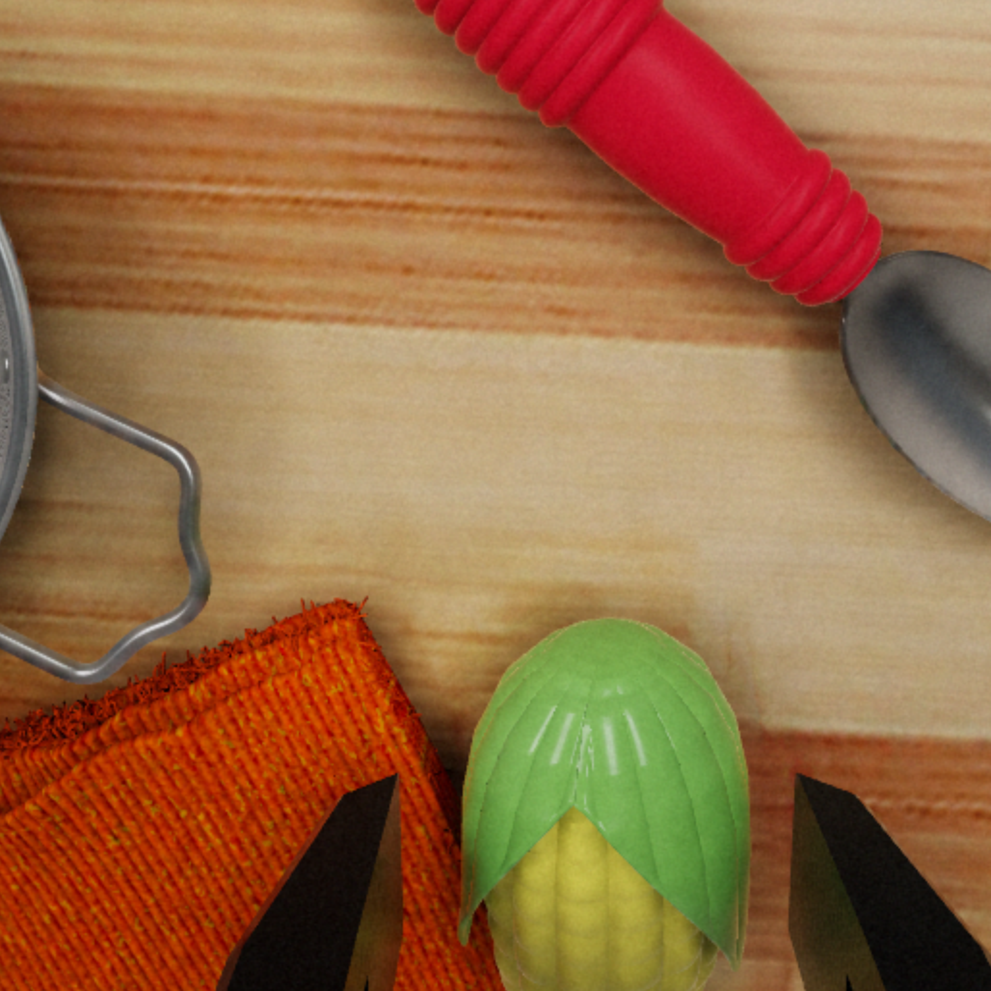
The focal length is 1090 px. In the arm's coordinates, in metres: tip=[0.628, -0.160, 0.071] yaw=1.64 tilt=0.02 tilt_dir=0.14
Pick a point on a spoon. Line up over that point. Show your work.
Spoon: at (964, 411)
Going straight down, the gripper lands at: (590, 758)
Error right in the image ≈ 0.055 m
Error up in the image ≈ 0.058 m
Image right, in the arm's axes = (cos(yaw), sin(yaw)) = (cos(1.64), sin(1.64)) = (-0.069, 0.998)
Image up, in the arm's axes = (-sin(yaw), cos(yaw)) = (-0.998, -0.069)
Move = error right × image right + error up × image up = 0.055 × (-0.069, 0.998) + 0.058 × (-0.998, -0.069) = (-0.062, 0.051) m
Goal = tip + move = (0.628, -0.160) + (-0.062, 0.051) = (0.566, -0.109) m
Distance to move = √((-0.062)² + 0.051²) = 0.080 m
Lined up to begin with (within 0.02 m)? 0.080 ≥ 0.02, so no
